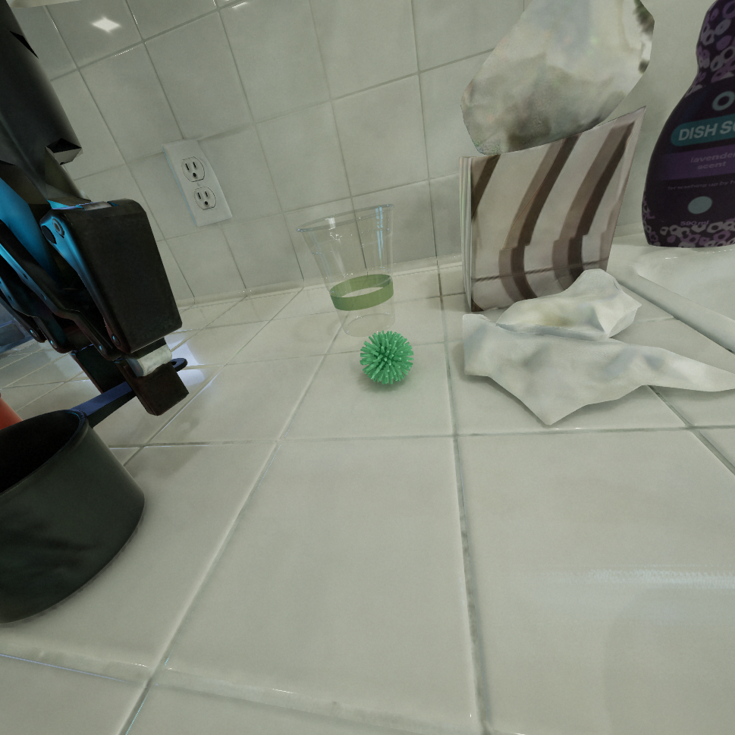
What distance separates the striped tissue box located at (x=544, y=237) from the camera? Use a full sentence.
From where the picture was taken, the striped tissue box located at (x=544, y=237) is about 10.1 inches away.
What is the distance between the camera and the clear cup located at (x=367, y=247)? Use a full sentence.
As far as I can tell, the clear cup located at (x=367, y=247) is 10.1 inches from the camera.
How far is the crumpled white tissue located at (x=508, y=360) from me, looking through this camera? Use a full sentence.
The camera sees the crumpled white tissue located at (x=508, y=360) at a depth of 8.1 inches.
